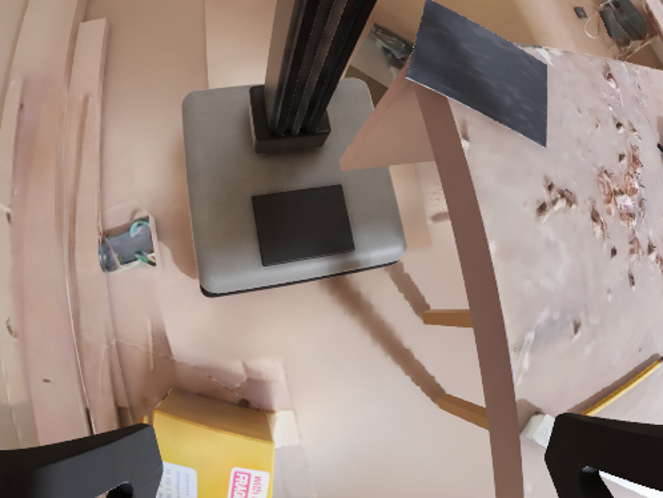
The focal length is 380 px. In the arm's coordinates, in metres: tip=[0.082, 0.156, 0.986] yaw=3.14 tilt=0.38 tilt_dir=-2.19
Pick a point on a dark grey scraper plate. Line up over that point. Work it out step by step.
Dark grey scraper plate: pixel (490, 80)
Going straight down, the gripper lands at: (254, 313)
Offset right in the picture ≈ 0.152 m
Offset up in the picture ≈ 0.197 m
Picture right, in the arm's axes = (cos(yaw), sin(yaw)) = (cos(3.14), sin(3.14)) = (-1.000, 0.002)
Picture up, in the arm's axes = (-sin(yaw), cos(yaw)) = (-0.002, -1.000)
Move = offset right · picture right + offset up · picture up = 0.152 · (-1.000, 0.002) + 0.197 · (-0.002, -1.000) = (-0.152, -0.197) m
New position = tip + move = (0.082, 0.156) + (-0.152, -0.197) = (-0.070, -0.041) m
Length of the move = √((-0.152)² + (-0.197)²) = 0.249 m
Lined up already (within 0.02 m)? 0.249 ≥ 0.02, so no
